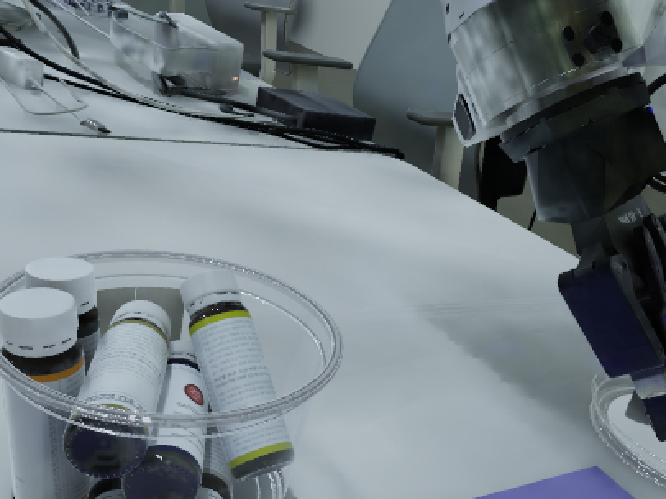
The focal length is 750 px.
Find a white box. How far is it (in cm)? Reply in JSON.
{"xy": [186, 40], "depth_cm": 97.1}
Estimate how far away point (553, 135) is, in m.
0.351
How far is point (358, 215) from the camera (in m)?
0.632
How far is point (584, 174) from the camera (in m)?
0.351
